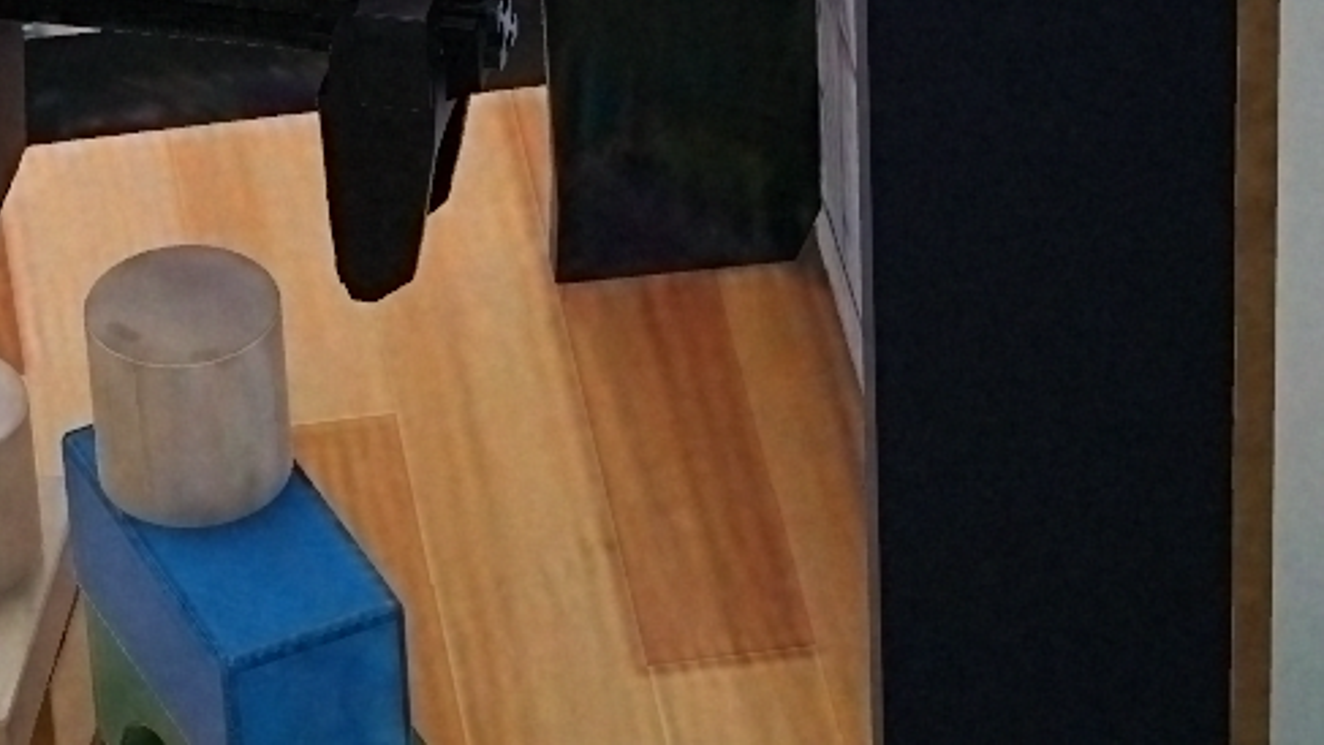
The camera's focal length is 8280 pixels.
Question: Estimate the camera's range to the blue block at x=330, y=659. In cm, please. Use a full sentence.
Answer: The camera sees the blue block at x=330, y=659 at a depth of 117.3cm.

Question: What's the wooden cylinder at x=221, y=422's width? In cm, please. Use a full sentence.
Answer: The real-world width of the wooden cylinder at x=221, y=422 is close to 2.8cm.

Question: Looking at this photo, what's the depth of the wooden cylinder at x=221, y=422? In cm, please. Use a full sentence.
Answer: The z-distance from the camera to the wooden cylinder at x=221, y=422 is 117.9cm.

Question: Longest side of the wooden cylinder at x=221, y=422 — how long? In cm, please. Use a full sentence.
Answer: Measured along its longest side, the wooden cylinder at x=221, y=422 is about 4.1cm.

